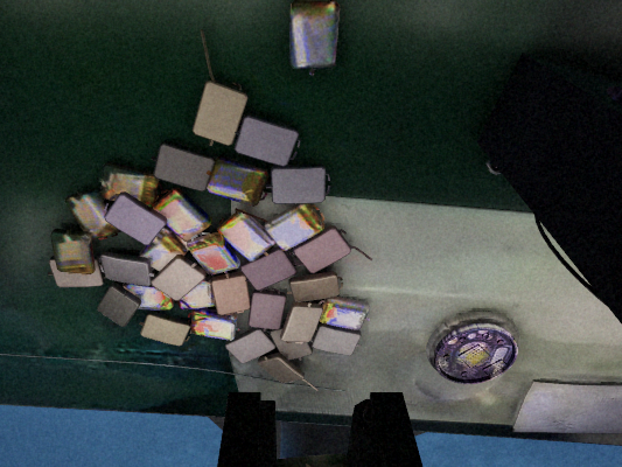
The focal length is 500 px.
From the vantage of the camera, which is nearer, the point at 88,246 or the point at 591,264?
the point at 591,264

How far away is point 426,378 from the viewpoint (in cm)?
29.6

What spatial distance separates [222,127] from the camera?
20.1 cm

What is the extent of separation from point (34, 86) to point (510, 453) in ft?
5.842

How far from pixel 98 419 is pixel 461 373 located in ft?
4.833

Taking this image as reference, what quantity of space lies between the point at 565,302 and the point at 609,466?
1.793 metres

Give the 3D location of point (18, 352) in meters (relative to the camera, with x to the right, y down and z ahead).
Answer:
(-0.166, 0.067, 0.273)

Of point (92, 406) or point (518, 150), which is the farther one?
point (92, 406)

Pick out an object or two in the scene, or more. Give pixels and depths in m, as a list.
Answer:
- battery [301,225]: 0.227 m

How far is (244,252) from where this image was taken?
23.4cm

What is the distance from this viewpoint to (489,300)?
0.263 metres

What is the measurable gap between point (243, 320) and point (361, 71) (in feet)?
0.465

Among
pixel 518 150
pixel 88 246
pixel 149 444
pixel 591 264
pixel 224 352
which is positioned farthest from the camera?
pixel 149 444

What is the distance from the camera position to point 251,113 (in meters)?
0.201

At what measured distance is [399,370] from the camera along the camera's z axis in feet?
0.955

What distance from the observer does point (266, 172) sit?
214mm

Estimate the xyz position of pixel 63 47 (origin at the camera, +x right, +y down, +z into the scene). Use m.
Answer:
(-0.095, -0.071, 0.185)

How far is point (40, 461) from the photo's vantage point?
1577mm
